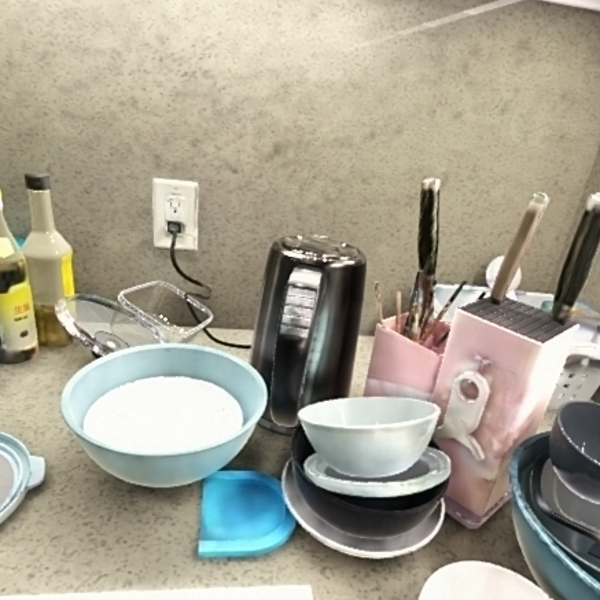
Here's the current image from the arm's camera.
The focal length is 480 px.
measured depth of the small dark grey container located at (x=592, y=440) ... 19.5 inches
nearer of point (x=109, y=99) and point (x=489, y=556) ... point (x=489, y=556)
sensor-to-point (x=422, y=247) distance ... 24.6 inches
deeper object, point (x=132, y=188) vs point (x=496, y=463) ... point (x=132, y=188)
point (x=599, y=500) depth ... 16.7 inches
